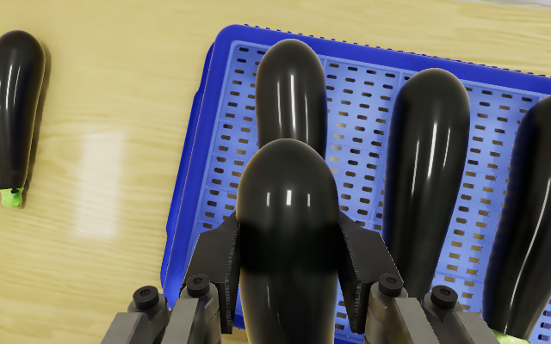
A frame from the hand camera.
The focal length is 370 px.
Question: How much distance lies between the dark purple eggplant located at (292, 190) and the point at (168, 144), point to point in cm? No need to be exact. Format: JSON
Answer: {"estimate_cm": 25}

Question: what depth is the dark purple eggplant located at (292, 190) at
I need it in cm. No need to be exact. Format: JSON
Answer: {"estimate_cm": 13}

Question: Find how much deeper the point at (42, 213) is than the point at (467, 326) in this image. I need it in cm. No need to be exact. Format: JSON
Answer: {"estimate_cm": 28}

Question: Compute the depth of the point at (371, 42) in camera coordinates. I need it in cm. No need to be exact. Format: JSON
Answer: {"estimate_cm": 33}

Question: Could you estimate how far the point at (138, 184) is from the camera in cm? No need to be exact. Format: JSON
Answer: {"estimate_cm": 35}

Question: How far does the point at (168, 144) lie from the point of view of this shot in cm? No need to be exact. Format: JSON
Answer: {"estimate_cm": 35}

